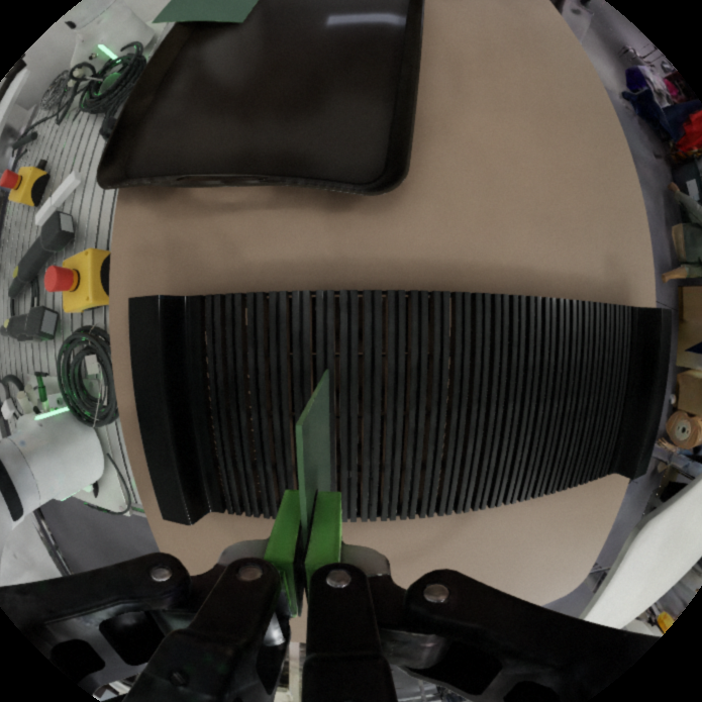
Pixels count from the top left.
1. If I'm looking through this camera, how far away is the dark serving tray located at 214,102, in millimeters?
186
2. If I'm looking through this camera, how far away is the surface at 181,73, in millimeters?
178
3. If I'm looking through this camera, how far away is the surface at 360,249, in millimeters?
214
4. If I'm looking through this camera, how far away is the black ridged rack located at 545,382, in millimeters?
201
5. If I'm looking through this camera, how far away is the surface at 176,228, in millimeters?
207
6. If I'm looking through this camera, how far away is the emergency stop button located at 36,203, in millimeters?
294
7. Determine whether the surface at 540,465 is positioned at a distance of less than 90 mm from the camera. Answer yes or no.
No.
